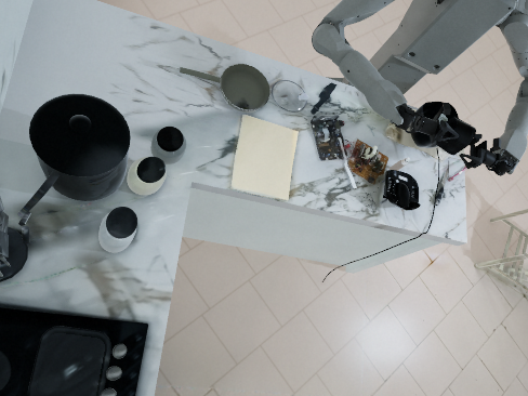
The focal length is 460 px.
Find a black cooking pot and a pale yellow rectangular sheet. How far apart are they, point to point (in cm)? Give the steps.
Black cooking pot: pixel (93, 145), depth ≈ 126.3 cm
Pale yellow rectangular sheet: pixel (263, 141), depth ≈ 178.5 cm
Difference across the image ≈ 42.2 cm
Depth difference = 178.5 - 126.3 = 52.2 cm
Total distance = sqrt(difference across the image^2 + depth difference^2) = sqrt(42.2^2 + 52.2^2) = 67.1 cm
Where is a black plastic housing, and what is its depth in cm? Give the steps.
Pixel: (467, 136)
Opposite edges: (447, 152), (464, 122)
Size in the image = sqrt((464 - 447)^2 + (152 - 122)^2) = 34 px
Physical size ≈ 13.8 cm
Depth = focal length * physical size / size in the image = 460 * 13.8 / 34 = 186.7 cm
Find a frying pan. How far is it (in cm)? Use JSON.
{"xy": [253, 95], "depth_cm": 182.7}
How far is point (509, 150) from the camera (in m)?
1.877
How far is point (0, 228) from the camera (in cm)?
125.5
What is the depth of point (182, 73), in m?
1.677
